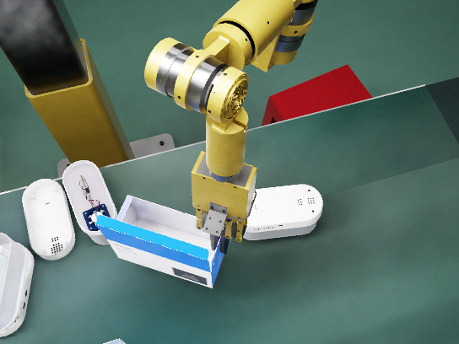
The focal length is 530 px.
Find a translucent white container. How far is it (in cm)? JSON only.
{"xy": [29, 267], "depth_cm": 103.2}
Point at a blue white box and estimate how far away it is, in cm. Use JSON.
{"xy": [187, 259], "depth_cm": 83.6}
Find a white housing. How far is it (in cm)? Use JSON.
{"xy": [98, 184], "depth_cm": 108.0}
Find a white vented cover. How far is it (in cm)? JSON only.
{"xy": [51, 213], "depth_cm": 111.3}
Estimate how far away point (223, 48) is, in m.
0.612
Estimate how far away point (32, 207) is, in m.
1.119
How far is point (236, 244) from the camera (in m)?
1.087
